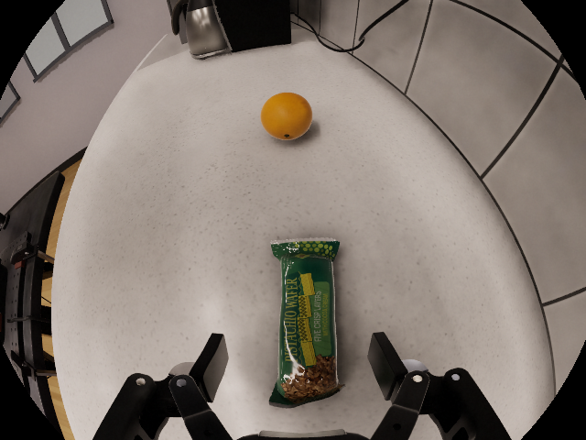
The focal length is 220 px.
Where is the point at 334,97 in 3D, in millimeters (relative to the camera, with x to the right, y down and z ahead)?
(66, -193, 302)

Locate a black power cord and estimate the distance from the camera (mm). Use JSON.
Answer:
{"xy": [383, 17], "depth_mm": 188}

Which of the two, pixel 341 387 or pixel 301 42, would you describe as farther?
pixel 301 42

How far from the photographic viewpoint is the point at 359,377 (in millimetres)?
134

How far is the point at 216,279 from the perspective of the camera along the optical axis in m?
0.176

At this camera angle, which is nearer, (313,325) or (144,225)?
(313,325)

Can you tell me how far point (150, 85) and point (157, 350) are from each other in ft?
1.838

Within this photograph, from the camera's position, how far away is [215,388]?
0.083 metres

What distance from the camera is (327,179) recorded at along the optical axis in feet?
0.732

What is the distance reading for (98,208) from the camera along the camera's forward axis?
0.216 meters

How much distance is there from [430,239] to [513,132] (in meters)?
0.178

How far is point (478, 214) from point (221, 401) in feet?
1.086

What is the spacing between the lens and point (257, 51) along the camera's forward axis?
42.7 cm

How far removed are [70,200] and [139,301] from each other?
26.1 cm

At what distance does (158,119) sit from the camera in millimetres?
299

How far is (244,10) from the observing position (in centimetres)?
33.3

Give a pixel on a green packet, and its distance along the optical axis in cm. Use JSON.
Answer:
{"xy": [308, 329], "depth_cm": 13.4}

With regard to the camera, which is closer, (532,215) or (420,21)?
(532,215)

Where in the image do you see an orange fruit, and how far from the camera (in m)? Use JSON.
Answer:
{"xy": [290, 119], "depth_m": 0.212}

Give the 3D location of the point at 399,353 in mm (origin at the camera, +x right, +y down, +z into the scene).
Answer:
(88, 109, 141)
